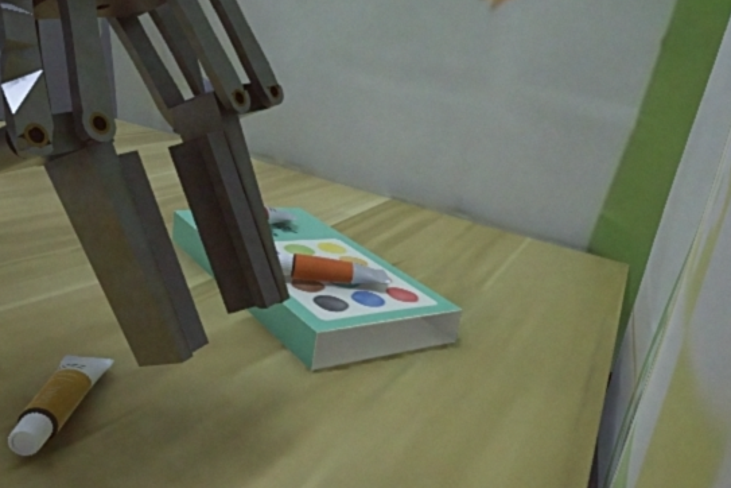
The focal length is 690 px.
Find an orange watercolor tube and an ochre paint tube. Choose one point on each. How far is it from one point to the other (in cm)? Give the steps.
Orange watercolor tube: pixel (310, 267), depth ≈ 36.1 cm
Ochre paint tube: pixel (85, 371), depth ≈ 27.0 cm
Difference across the image ≈ 8.5 cm
Depth difference = 36.1 - 27.0 = 9.1 cm
Distance = √(difference across the image² + depth difference²) = √(8.5² + 9.1²) = 12.5 cm
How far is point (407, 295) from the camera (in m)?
0.375
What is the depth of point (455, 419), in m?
0.305
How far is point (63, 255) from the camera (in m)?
0.395
